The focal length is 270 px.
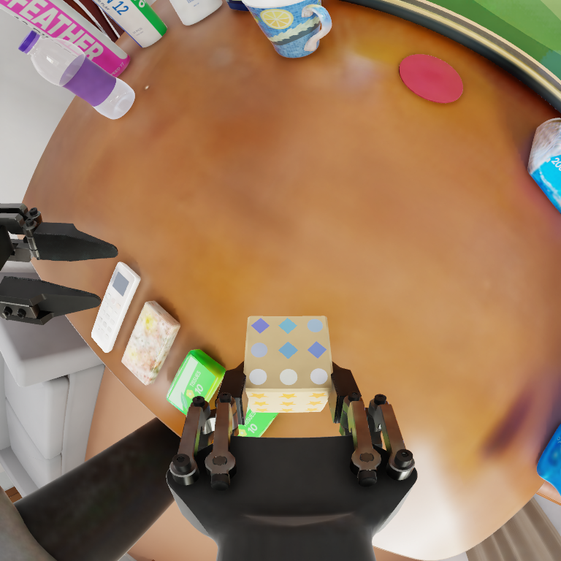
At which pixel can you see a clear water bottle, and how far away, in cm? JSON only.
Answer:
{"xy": [72, 69], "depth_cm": 21.3}

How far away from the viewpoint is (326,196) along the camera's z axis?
0.916ft

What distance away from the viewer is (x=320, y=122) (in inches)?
11.04

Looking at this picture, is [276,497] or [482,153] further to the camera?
[482,153]

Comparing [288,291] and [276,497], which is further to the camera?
[288,291]

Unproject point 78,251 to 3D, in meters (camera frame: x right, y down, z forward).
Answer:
(-0.122, -0.017, 0.133)

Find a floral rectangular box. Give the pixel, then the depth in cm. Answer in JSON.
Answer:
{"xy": [138, 358], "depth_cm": 31.3}

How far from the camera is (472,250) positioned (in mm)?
243

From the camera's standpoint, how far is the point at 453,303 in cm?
24.8

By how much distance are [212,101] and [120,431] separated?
1.781m

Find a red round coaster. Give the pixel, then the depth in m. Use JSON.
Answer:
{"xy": [434, 73], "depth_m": 0.242}

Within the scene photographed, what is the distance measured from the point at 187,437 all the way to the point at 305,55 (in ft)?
1.369

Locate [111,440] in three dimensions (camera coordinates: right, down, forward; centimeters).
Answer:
(-110.6, 104.8, 133.8)

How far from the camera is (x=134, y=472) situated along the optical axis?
0.258m

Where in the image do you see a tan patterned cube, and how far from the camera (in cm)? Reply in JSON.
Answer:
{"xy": [282, 344], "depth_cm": 16.6}

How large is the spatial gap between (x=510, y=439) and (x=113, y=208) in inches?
25.22

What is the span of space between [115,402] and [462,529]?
1.692 m

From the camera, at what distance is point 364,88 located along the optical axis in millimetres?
268

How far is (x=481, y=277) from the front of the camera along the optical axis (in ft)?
0.789

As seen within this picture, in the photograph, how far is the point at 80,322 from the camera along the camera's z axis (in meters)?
0.365
